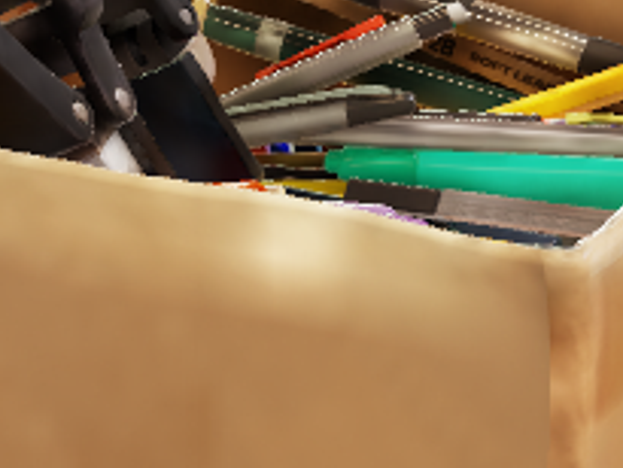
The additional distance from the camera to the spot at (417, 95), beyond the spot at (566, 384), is 20 cm.
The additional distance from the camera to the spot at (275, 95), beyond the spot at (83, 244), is 15 cm.
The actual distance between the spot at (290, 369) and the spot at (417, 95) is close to 19 cm.
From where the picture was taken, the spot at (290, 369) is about 91 cm away.
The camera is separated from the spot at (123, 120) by 98 cm.
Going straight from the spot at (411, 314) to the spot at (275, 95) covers 18 cm.
